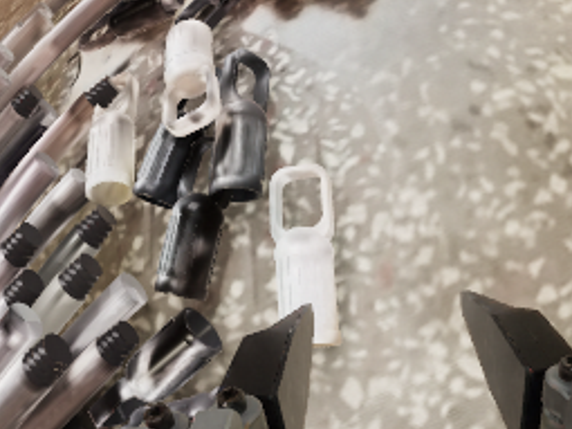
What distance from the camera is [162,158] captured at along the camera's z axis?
0.230 meters

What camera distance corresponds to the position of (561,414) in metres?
0.058

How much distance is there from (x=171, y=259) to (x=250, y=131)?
0.071 m

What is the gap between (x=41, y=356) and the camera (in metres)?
0.169

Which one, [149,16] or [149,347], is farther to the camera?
[149,16]

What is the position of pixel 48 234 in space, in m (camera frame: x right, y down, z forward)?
(-0.140, 0.006, 0.239)

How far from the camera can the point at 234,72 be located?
226mm

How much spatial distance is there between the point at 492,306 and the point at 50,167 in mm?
249

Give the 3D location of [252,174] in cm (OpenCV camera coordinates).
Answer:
(-1.6, -2.0, 21.6)

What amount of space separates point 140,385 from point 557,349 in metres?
0.184

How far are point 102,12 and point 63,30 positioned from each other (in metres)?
0.030

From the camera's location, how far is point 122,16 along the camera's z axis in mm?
298

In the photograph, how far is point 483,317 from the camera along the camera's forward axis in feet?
0.327

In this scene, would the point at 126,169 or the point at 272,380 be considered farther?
the point at 126,169

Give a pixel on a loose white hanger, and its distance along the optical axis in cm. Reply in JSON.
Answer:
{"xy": [301, 252], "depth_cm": 18.9}

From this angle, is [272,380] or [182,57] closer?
[272,380]

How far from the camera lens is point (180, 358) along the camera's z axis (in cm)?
19.6

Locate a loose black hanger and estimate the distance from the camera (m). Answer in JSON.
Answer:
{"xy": [189, 277], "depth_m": 0.207}

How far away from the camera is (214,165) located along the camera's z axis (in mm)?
220
